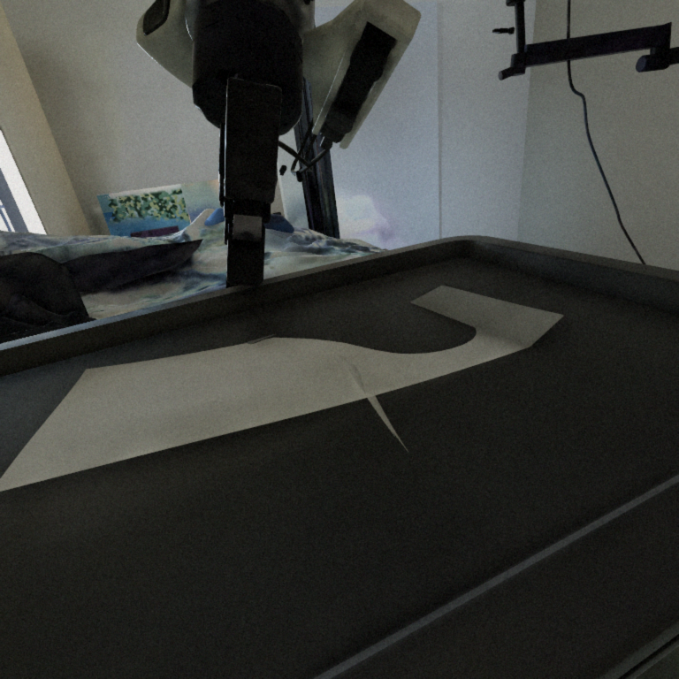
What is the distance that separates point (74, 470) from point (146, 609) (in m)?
0.049

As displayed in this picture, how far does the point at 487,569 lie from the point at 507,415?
0.055 metres

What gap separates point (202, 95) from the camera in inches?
10.04

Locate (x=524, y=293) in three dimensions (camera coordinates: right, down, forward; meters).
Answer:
(0.104, -0.026, 0.218)

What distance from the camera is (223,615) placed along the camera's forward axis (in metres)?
0.082

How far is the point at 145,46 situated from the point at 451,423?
34.1 centimetres

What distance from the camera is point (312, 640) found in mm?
76

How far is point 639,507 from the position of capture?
0.079 meters

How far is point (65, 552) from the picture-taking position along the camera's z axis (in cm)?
10.3

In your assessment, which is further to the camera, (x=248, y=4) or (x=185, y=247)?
(x=185, y=247)

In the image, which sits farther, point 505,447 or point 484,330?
point 484,330

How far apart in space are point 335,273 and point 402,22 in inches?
6.30

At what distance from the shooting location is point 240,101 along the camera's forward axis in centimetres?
20.3

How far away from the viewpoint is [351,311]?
22.8 centimetres

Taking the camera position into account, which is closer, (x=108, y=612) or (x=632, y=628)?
(x=632, y=628)

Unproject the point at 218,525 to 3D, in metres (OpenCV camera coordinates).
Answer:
(-0.032, 0.049, 0.103)

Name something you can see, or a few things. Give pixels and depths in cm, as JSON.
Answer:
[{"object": "white card", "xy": [287, 383], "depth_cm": 15.6}]

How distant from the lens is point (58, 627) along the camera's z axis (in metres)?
0.085
